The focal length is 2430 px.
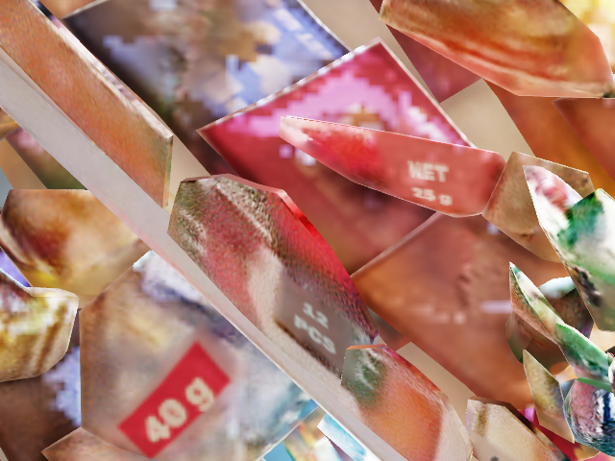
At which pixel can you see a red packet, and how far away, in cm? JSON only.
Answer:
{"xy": [415, 179], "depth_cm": 107.2}

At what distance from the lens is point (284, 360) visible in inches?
44.37

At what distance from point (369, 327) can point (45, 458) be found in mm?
431

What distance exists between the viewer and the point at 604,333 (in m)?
1.059

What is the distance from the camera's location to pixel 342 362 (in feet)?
3.411

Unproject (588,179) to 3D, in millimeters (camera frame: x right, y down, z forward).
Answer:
(122, -22, 1056)

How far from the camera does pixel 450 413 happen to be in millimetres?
998

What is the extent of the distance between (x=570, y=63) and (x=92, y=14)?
23.4 cm

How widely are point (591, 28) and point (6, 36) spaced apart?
0.283m

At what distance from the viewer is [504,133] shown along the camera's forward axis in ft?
3.845

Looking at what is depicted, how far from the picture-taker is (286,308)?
1.054m

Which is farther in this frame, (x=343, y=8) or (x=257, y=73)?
(x=343, y=8)

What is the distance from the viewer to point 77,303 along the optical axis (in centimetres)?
141.9

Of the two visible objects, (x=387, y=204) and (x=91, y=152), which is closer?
(x=387, y=204)

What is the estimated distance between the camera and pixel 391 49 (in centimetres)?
120.7

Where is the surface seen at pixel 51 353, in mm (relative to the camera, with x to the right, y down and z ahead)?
(-150, 72, 1419)

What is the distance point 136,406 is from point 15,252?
128 mm

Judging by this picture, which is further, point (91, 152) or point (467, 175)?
point (91, 152)
